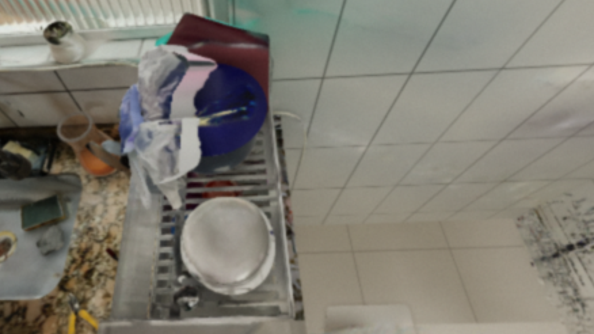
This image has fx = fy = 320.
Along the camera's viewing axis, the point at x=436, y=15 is 0.68 m out.
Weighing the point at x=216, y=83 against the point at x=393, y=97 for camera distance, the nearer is the point at x=216, y=83.
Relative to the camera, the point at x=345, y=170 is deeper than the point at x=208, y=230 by 0.75 m.
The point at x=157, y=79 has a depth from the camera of 0.45 m.
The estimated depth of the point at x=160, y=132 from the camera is 0.43 m.
